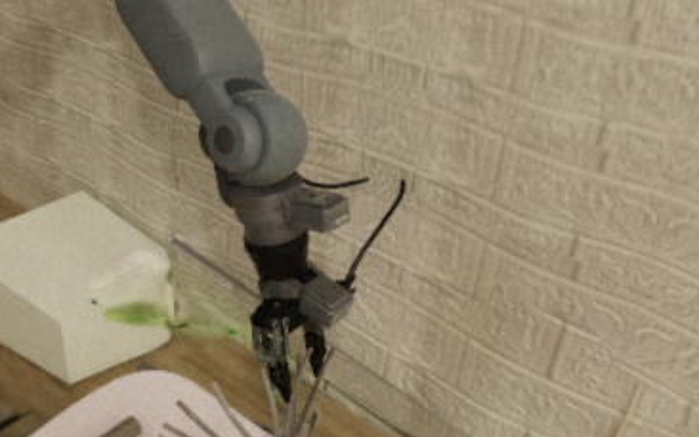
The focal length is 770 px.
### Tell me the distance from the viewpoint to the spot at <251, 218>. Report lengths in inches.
30.3 inches

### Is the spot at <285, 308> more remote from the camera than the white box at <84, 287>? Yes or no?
no

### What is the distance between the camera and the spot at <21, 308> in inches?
43.5 inches

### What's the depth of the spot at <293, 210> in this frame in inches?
29.9 inches

